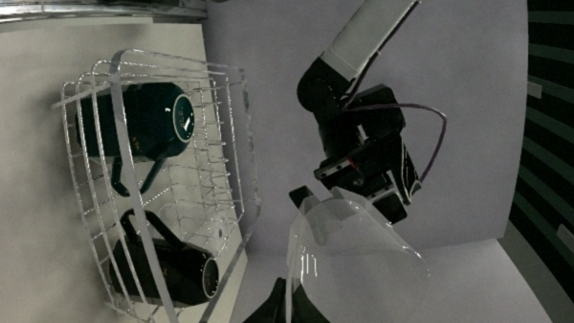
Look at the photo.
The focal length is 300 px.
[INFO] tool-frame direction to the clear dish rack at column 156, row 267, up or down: Down
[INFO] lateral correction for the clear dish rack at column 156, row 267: Left
